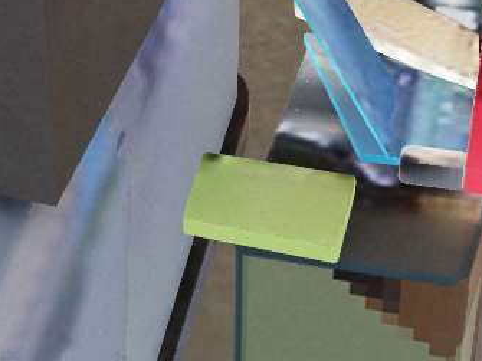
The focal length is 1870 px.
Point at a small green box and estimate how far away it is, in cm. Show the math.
Location: (246, 189)
Endpoints: (191, 189), (347, 220)
Size in pixels = √((347 − 191)² + (220 − 189)²) = 159 px
True size ≈ 6.9 cm
Distance = focal length × true size / size in pixels = 1870 × 6.9 / 159 = 81.2 cm
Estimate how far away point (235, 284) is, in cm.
81.7
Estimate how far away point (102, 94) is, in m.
0.740
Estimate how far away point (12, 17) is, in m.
0.656
